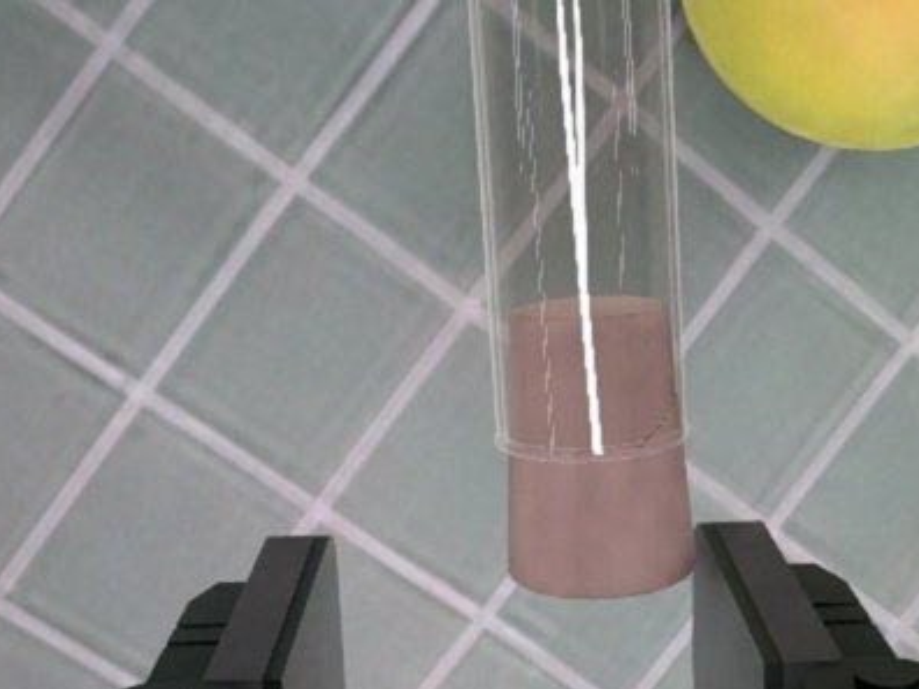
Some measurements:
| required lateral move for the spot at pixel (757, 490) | right |
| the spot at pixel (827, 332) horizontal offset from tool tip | 2.5 in to the right |
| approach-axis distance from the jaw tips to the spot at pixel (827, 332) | 5.4 in |
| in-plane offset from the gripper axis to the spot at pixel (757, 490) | 2.0 in to the right, 1.2 in down |
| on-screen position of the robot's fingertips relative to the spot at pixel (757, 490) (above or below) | below |
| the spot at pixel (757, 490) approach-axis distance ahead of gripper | 5.2 in |
